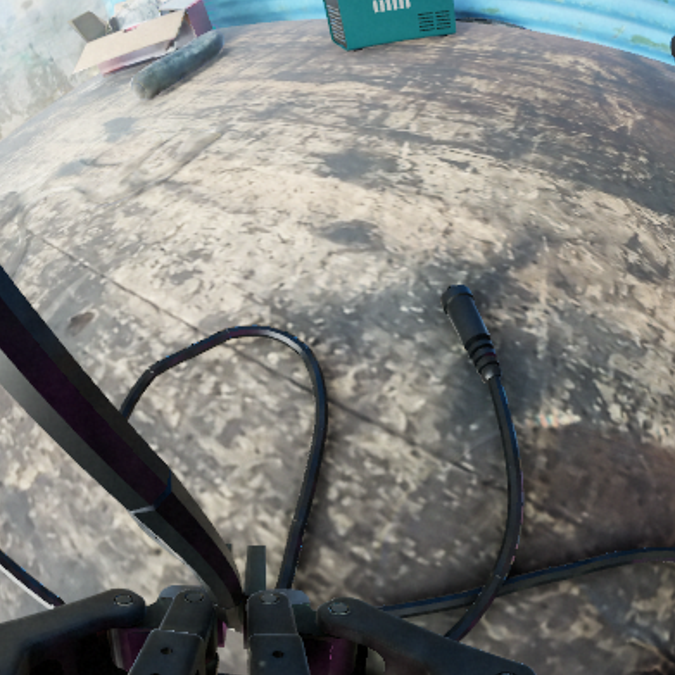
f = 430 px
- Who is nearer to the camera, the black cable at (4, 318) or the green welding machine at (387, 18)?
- the black cable
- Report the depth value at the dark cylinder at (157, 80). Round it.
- 67 centimeters
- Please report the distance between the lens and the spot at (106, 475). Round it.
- 4 centimeters
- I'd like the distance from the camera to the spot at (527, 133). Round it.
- 42 centimeters
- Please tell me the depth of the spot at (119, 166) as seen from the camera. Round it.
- 52 centimeters
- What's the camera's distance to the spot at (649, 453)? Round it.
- 20 centimeters
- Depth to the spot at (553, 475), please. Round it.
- 21 centimeters
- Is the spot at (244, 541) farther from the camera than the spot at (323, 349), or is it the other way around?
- the spot at (323, 349)
